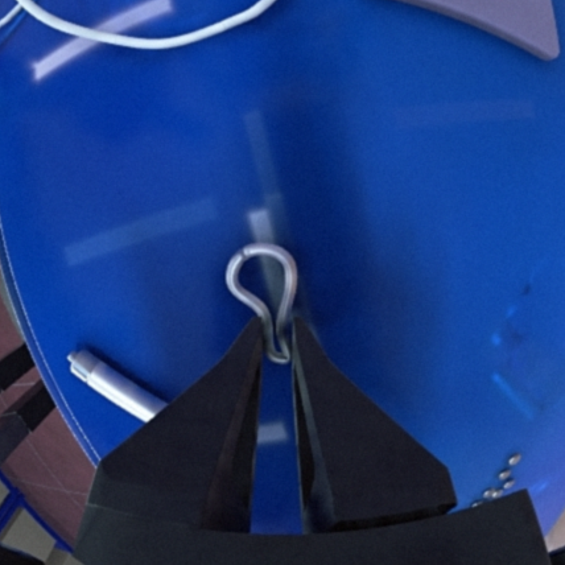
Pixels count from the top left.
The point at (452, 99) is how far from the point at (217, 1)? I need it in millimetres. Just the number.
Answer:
97
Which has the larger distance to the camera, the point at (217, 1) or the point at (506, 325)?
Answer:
point at (506, 325)
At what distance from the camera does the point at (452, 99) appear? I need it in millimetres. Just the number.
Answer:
92
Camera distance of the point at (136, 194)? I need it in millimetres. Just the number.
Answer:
105
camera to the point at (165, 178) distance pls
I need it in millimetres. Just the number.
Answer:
103
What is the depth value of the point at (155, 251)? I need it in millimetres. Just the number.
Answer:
111
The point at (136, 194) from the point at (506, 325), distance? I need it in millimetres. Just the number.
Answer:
164
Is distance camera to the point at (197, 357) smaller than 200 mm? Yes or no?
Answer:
yes
